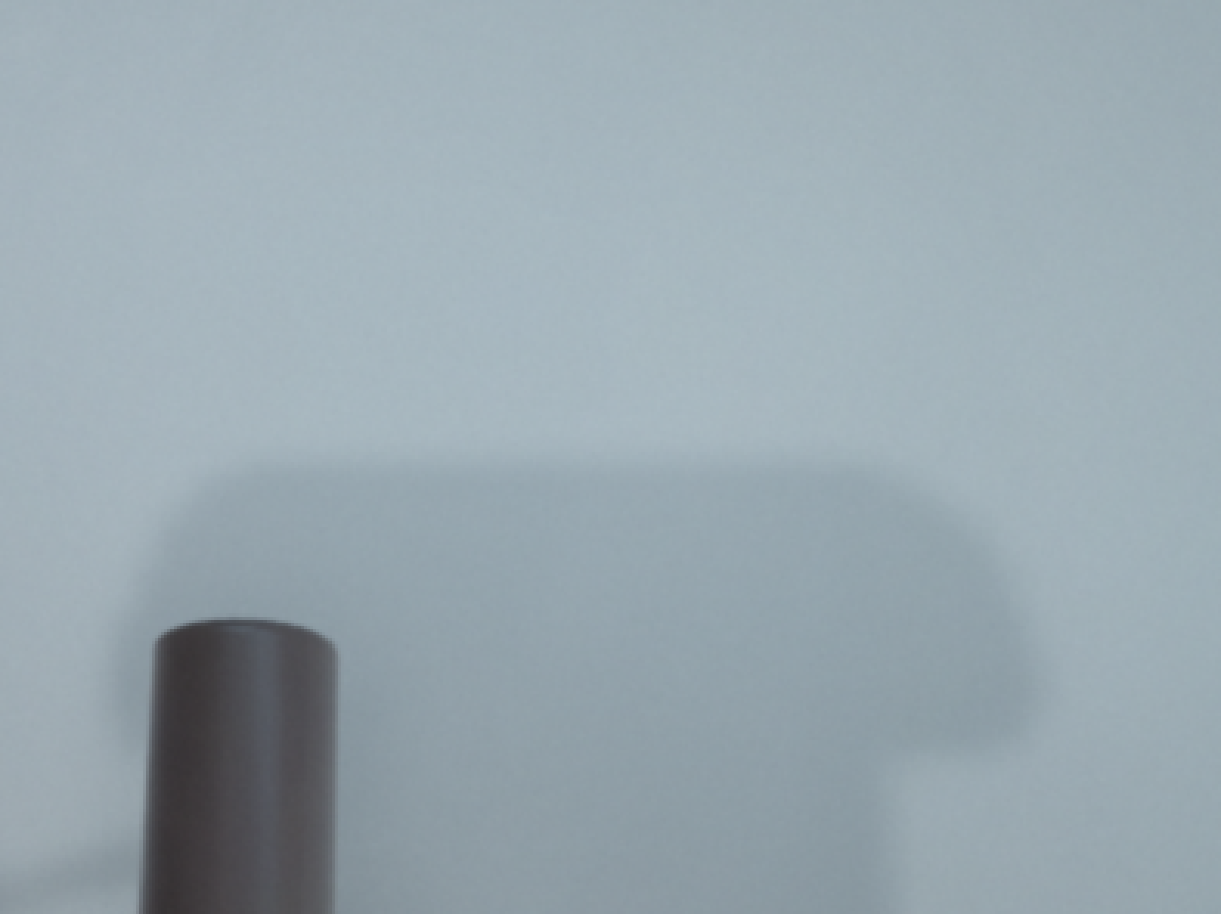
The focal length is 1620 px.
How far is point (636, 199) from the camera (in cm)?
17.1
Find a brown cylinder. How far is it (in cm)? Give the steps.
Location: (252, 779)
Edges: (142, 809), (337, 811)
Size in pixels = sqrt((337 - 142)^2 + (811 - 809)^2) = 195 px
Real size: about 1.2 cm
Distance from the camera = focal length * real size / size in pixels = 1620 * 1.2 / 195 = 10.0 cm
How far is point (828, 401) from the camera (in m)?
0.163
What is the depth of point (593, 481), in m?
0.160
